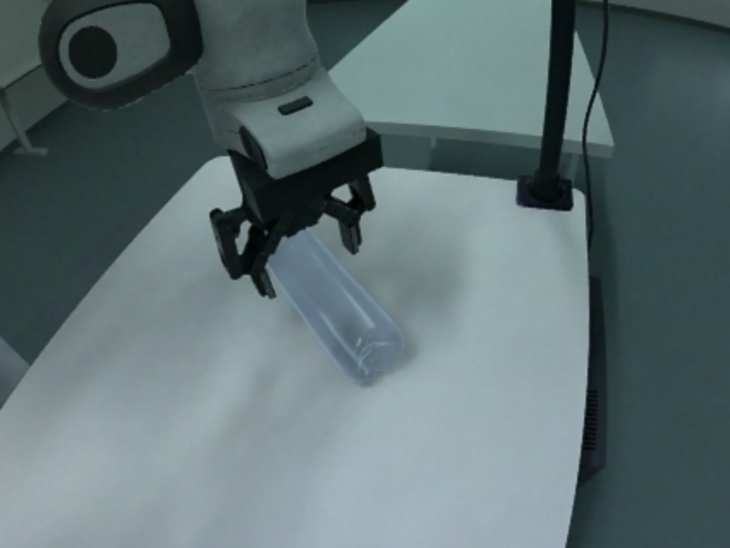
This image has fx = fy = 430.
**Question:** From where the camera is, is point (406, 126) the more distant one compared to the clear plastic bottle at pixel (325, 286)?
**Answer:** Yep

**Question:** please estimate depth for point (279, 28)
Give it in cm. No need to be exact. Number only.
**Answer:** 22

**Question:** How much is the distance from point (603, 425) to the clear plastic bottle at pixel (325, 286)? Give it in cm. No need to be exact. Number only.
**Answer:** 55

